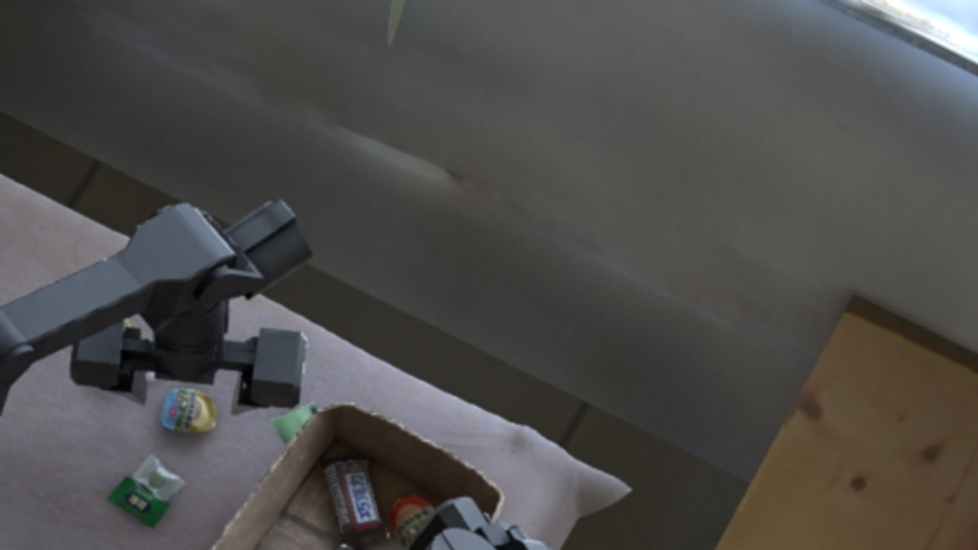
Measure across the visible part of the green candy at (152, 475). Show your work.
Physical size ≈ 3.6 cm
Endpoints: (140, 465), (174, 492)
Apparent size = √((174 - 140)² + (492 - 465)²) = 43 px
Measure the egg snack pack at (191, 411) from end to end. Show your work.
Physical size ≈ 4.3 cm
Endpoints: (162, 411), (214, 411)
Apparent size = 214 - 162 = 52 px
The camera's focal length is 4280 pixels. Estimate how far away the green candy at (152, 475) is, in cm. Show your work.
Depth = focal length · physical size / apparent size = 4280 · 3.6 / 43 = 358.3 cm
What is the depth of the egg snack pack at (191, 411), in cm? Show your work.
Depth = focal length · physical size / apparent size = 4280 · 4.3 / 52 = 353.9 cm
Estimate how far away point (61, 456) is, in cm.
353.8
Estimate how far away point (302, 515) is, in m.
3.516
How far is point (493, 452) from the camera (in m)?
3.561
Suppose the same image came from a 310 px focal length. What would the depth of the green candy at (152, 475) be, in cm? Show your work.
Depth = focal length · physical size / apparent size = 310 · 3.6 / 43 = 26.0 cm
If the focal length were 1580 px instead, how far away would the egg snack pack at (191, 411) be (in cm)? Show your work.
Depth = focal length · physical size / apparent size = 1580 · 4.3 / 52 = 130.7 cm
